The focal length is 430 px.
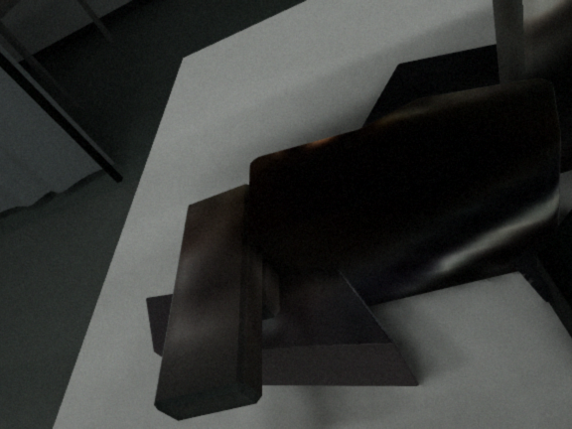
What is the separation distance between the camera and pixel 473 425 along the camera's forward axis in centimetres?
23.7

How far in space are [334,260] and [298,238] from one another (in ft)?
0.102

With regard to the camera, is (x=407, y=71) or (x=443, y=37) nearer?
(x=407, y=71)

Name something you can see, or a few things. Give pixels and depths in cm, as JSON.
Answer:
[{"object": "dark glossy panel", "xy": [357, 195], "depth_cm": 23.7}]

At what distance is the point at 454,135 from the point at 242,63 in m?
0.507

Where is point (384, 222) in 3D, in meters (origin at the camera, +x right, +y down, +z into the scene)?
(0.056, 0.005, 0.244)

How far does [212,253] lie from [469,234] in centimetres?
15.2

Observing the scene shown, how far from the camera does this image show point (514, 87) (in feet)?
0.781

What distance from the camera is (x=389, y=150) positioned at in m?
0.248

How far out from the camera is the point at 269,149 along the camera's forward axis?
491 mm

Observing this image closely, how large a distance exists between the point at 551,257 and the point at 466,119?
91 millimetres

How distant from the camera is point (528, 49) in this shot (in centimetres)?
22.8

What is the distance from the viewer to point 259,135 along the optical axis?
0.519 meters

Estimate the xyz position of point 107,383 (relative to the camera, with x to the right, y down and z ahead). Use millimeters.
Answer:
(-152, 145, 369)

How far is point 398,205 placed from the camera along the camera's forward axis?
0.233 meters

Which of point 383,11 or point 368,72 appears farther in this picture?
point 383,11

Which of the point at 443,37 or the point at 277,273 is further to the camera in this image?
the point at 443,37

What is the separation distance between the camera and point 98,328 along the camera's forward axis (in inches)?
16.52
